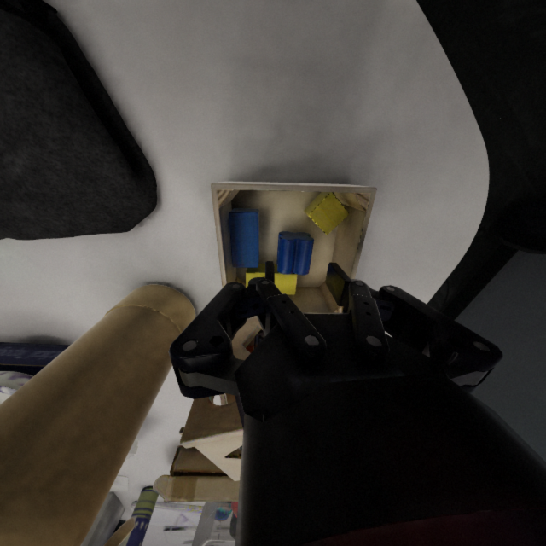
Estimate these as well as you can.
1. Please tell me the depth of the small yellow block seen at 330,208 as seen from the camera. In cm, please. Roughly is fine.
18
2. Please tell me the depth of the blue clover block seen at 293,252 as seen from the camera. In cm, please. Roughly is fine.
20
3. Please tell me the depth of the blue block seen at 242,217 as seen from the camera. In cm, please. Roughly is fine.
19
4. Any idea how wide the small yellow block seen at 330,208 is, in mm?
36
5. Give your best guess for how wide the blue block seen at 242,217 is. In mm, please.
30
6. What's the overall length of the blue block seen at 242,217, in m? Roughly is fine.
0.06
